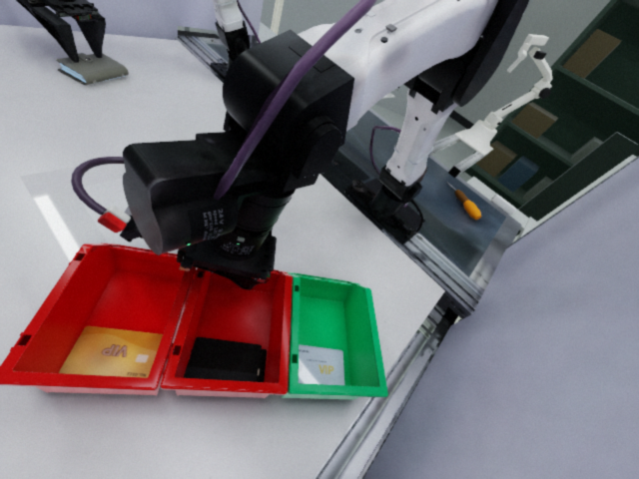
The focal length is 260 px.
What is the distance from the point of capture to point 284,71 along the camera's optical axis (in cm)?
16.8

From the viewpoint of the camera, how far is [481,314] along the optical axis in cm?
50.5

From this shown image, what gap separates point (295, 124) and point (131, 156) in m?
0.10

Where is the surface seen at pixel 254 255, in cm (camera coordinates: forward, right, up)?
(29.7, -7.3, -1.8)

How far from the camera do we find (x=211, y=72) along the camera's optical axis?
81.0 centimetres

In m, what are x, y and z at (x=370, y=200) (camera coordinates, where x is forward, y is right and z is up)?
(0.647, 0.126, 0.096)

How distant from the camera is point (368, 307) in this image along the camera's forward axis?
1.227 ft

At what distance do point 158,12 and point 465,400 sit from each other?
3.997ft

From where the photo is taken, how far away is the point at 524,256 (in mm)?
576

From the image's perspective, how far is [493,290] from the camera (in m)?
0.56

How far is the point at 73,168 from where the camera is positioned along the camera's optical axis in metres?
0.44

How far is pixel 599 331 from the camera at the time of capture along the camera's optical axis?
0.825 feet

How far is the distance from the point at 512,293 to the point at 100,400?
61.3cm

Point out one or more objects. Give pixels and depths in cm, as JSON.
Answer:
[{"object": "green plastic bin", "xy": [351, 321], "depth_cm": 41.2}, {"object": "orange screwdriver", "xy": [475, 215], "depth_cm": 77.3}, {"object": "card holder", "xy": [97, 69], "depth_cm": 59.0}, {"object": "red plastic bin", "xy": [270, 300], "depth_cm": 41.3}]

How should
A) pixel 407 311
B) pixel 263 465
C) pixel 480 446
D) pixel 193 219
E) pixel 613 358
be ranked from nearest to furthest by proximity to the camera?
pixel 193 219 < pixel 613 358 < pixel 480 446 < pixel 263 465 < pixel 407 311

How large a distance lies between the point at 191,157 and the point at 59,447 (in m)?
0.31

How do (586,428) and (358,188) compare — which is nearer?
(586,428)

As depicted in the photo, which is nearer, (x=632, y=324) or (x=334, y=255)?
(x=632, y=324)
